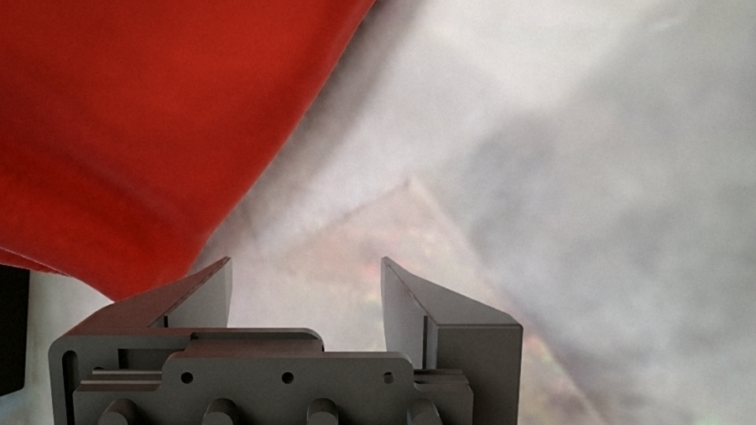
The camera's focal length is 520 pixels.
Question: Pixel (222, 217): nearer than 10 inches to the end effector's fingertips?
Options: No | Yes
Answer: Yes

Question: How far away from the fingertips is pixel (650, 275)?
Options: 11.5 inches | 6.7 inches | 19.7 inches | 3.9 inches
Answer: 6.7 inches

Question: how far in front of the tool tip is pixel (2, 68), along the approach
Options: 1.2 inches | 0.6 inches
Answer: 0.6 inches

Question: Do I correct left or right to get aligned with pixel (2, 68)?
Options: right | left
Answer: left

Question: Up or down relative to the camera picture to get the arm pointing at pixel (2, 68)?
Options: up | down
Answer: up

